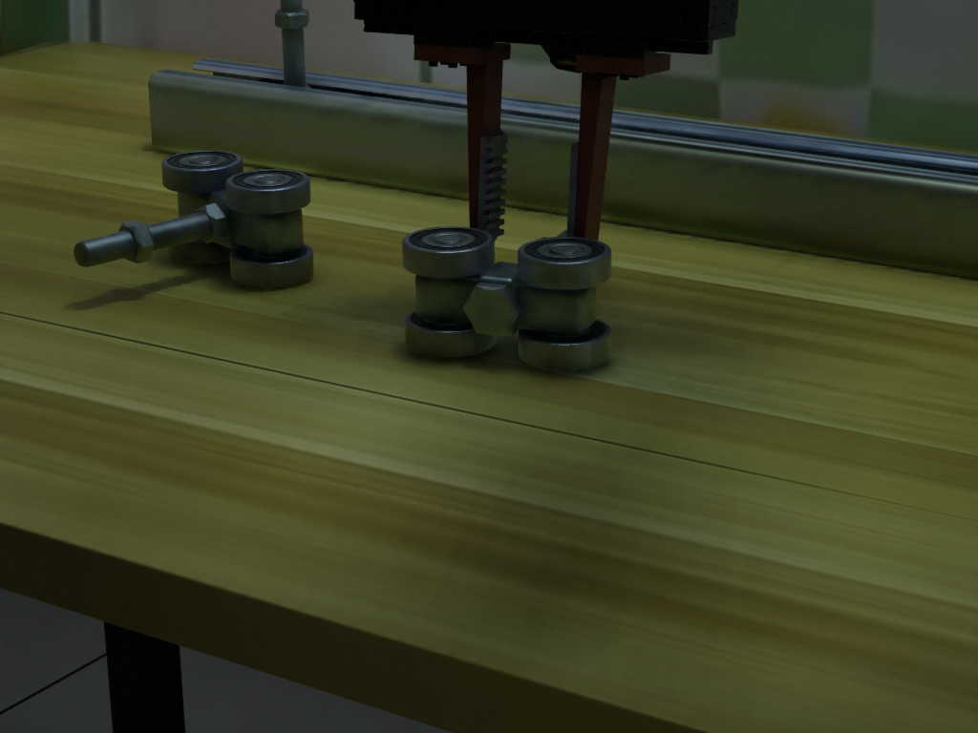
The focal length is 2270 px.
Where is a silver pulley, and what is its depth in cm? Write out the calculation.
Pixel: (476, 297)
Edges: (415, 295), (595, 300)
Size in the image = √((595 − 415)² + (300 − 295)²) = 180 px
Real size ≈ 6.8 cm
Distance = focal length × real size / size in the image = 2270 × 6.8 / 180 = 85.8 cm
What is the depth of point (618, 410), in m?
0.798
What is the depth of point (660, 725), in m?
0.588
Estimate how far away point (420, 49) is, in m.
0.862
